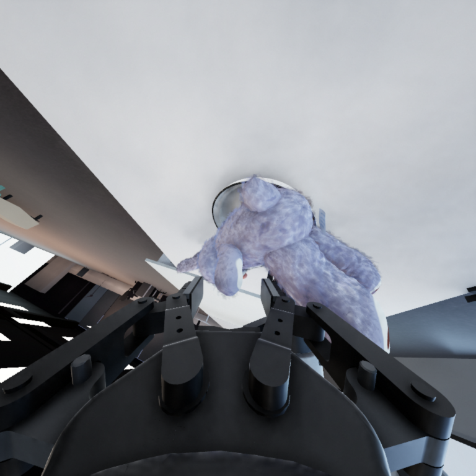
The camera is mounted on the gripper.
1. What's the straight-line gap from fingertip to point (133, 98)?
11.0 inches
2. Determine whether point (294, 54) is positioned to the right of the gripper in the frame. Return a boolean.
true
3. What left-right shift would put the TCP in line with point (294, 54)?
2.1 inches right
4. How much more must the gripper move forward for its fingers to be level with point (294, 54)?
0.4 inches
